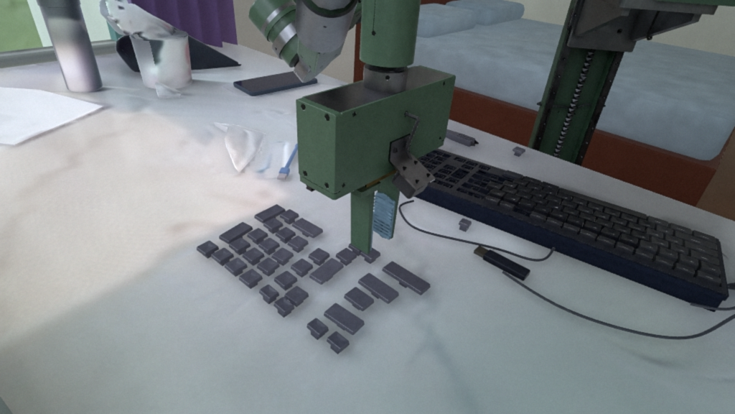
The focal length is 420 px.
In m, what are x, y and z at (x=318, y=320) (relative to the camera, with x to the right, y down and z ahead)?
(-0.043, 0.099, 0.369)

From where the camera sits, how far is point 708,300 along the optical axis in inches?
16.60

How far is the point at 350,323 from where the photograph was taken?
0.369m

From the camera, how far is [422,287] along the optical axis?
0.412 m

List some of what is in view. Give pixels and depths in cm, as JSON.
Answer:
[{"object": "black keyboard", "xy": [608, 231], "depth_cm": 48.6}, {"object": "dark grey cable", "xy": [508, 266], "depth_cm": 45.1}, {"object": "whitish container", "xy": [153, 46], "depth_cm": 80.4}, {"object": "thermos bottle", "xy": [67, 41], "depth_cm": 76.5}, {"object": "white paper", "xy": [27, 123], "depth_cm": 68.4}]

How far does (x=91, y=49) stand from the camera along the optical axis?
805 mm

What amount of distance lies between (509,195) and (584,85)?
2.248 feet

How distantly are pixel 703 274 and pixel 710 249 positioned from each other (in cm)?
6.4

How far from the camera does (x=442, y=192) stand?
0.543 metres

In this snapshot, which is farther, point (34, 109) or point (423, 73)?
point (34, 109)

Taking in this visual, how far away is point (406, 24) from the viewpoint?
0.307 metres

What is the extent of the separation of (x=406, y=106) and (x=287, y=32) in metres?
0.288

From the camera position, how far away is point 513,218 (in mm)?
503

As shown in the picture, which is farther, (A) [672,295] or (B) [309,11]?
(A) [672,295]

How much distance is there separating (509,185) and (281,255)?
0.320m

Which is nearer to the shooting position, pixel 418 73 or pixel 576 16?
pixel 418 73

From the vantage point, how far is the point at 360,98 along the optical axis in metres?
0.320

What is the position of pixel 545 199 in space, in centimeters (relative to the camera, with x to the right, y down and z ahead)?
(23.9, -1.0, 56.8)
